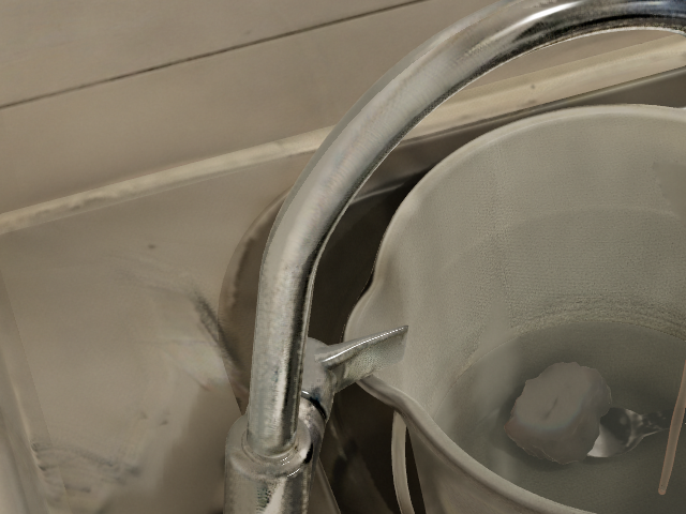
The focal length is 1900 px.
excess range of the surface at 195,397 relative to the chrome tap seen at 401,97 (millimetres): 291
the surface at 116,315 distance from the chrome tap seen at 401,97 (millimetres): 362
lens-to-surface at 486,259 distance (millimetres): 1101
